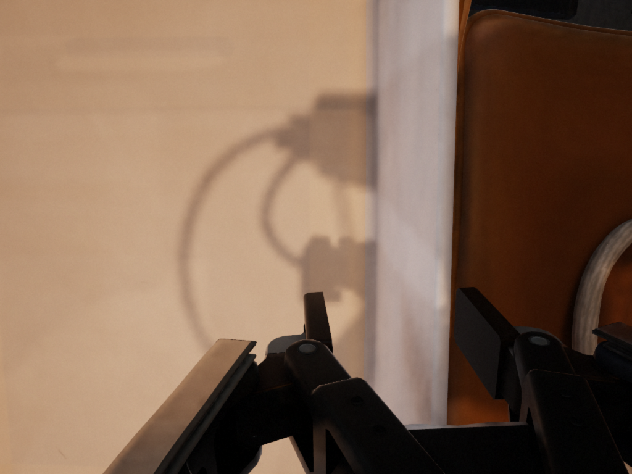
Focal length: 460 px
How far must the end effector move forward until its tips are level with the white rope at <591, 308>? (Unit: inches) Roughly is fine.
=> About 4 inches
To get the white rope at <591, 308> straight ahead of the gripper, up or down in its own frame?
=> Down
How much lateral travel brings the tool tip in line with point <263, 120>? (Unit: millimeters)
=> 54 millimeters left
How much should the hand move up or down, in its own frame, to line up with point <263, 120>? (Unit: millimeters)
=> 62 millimeters up
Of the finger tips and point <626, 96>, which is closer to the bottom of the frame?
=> The finger tips
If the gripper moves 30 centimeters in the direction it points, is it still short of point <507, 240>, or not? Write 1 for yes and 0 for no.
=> 0
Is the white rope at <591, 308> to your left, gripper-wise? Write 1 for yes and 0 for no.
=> 0
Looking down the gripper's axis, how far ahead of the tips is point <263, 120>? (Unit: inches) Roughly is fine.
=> About 5 inches
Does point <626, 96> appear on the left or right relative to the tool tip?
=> Right
